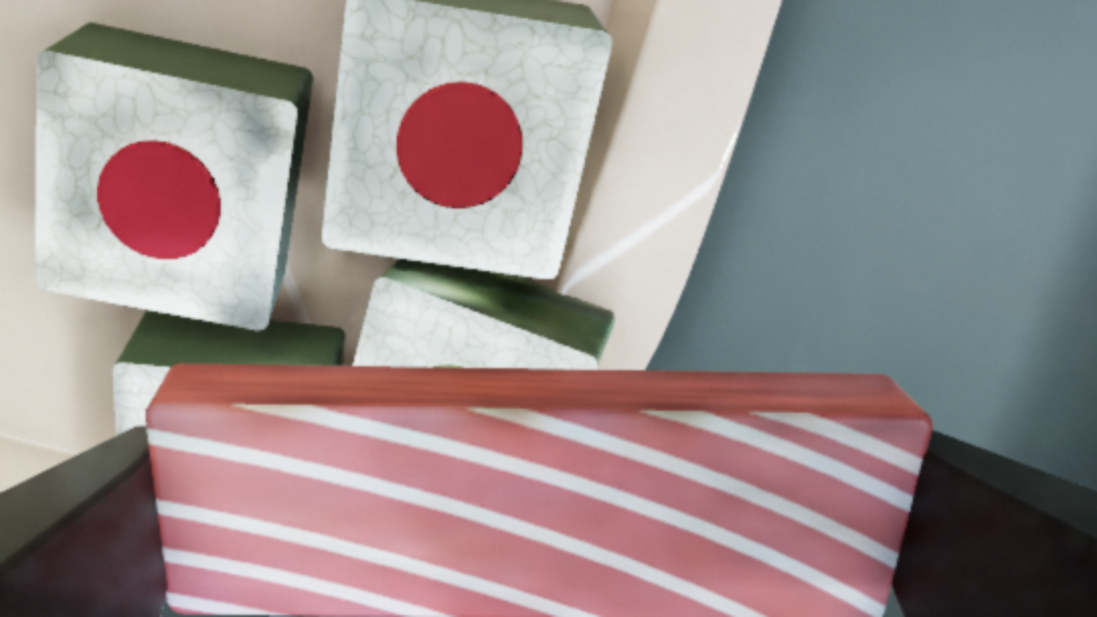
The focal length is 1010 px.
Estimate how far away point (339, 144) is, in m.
0.15
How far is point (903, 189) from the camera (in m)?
0.17
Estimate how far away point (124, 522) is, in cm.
9.2
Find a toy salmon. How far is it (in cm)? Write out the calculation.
Location: (363, 498)
Edges: (154, 488), (912, 499)
Apparent size = √((912 − 154)² + (499 − 488)²) = 758 px
Real size ≈ 7.5 cm
Depth = focal length × real size ÷ apparent size = 1010 × 7.5 ÷ 758 = 10.0 cm
